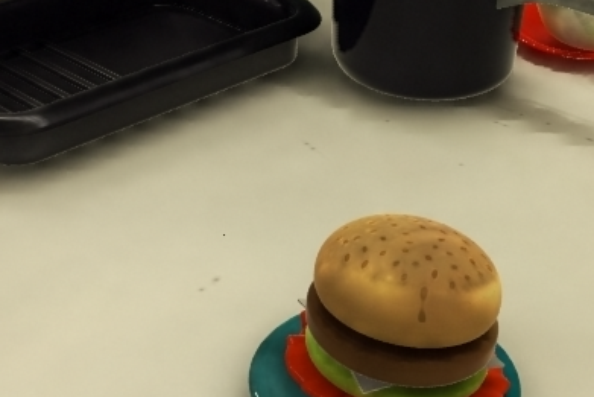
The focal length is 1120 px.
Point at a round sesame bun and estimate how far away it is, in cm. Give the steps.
Pixel: (395, 277)
Edges: (316, 257), (500, 303)
Size in the image = √((500 − 316)² + (303 − 257)²) = 190 px
Physical size ≈ 6.4 cm
Distance from the camera = focal length × physical size ÷ size in the image = 1120 × 6.4 ÷ 190 = 37.7 cm
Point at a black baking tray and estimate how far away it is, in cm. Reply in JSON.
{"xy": [107, 52], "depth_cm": 66.4}
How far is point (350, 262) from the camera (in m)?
0.367
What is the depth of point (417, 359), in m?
0.363
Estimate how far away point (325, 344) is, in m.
0.373
